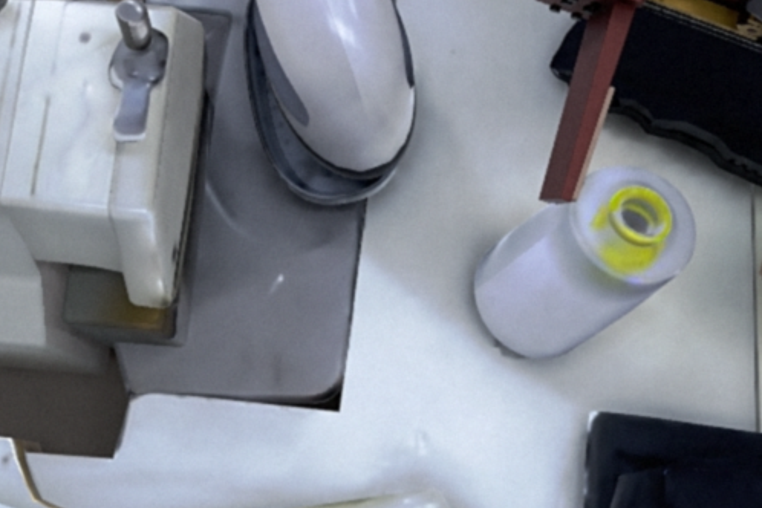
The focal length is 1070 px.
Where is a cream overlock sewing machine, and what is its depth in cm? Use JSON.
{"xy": [58, 176], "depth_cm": 40.4}
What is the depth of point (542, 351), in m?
0.457
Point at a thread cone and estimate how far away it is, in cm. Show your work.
Position in the image: (599, 242)
Edges: (544, 207), (624, 315)
Apparent size = sqrt((624 - 544)^2 + (315 - 207)^2) = 134 px
Actual size: about 5.1 cm
Depth = focal length * actual size / apparent size = 1070 * 5.1 / 134 = 40.7 cm
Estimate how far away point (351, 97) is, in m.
0.409
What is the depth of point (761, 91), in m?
0.479
